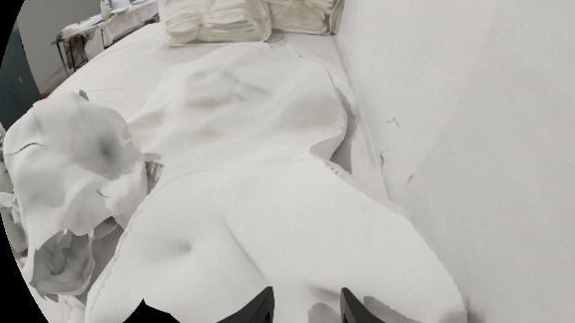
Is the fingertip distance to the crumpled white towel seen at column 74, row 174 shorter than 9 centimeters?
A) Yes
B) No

B

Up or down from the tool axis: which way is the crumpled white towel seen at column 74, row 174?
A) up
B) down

A

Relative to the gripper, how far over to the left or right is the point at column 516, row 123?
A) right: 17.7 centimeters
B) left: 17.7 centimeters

A

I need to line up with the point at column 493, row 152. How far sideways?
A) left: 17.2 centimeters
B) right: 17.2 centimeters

B

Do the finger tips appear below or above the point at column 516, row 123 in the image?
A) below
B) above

A

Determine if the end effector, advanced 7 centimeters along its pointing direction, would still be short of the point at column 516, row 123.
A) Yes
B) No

B

